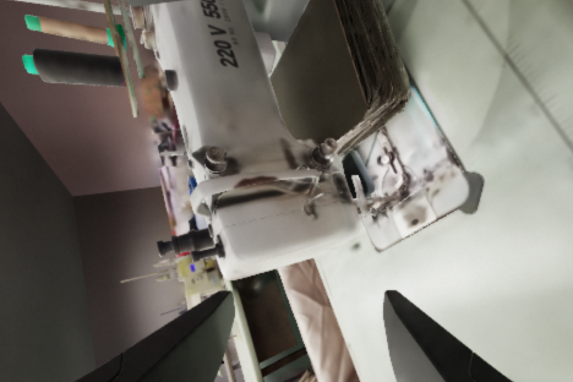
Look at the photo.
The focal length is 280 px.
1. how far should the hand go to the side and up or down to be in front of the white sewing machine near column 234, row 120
7.5 cm left, 5.6 cm up.
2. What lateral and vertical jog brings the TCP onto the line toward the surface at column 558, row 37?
16.8 cm right, 11.1 cm up.
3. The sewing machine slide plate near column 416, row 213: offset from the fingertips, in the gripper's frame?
11.3 cm right, 5.0 cm down, 23.5 cm forward.
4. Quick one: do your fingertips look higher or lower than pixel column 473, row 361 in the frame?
Higher.
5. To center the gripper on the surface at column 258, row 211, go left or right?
Left.
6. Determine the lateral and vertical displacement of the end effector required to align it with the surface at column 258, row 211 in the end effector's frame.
5.0 cm left, 1.3 cm down.
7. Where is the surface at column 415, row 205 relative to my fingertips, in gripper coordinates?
11.1 cm right, 4.0 cm down, 23.8 cm forward.
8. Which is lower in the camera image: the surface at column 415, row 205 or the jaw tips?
The jaw tips.
